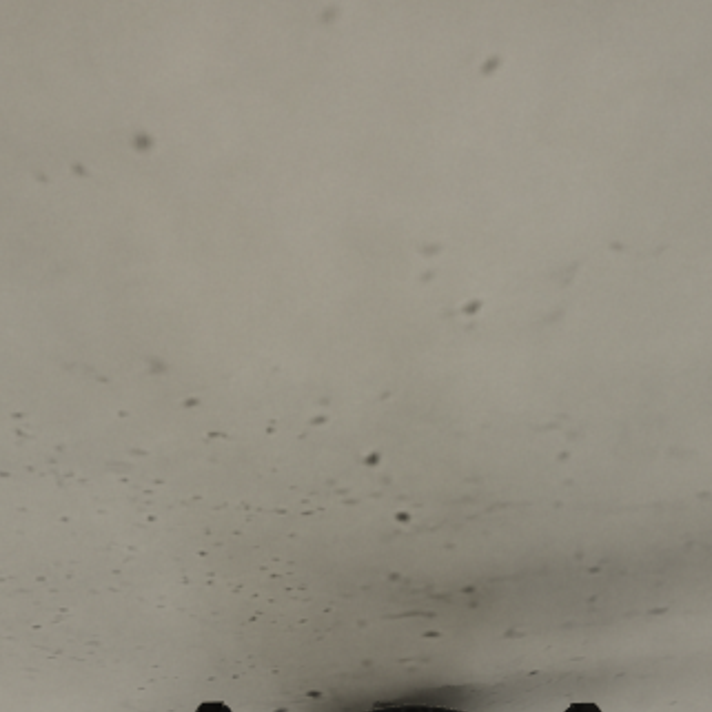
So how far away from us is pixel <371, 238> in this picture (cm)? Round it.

8 cm

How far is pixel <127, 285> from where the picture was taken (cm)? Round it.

8 cm

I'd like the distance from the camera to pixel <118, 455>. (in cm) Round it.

9 cm

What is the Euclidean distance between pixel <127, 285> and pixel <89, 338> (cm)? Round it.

1 cm

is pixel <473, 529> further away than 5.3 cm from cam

yep

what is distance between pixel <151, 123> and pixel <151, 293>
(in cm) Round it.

2 cm

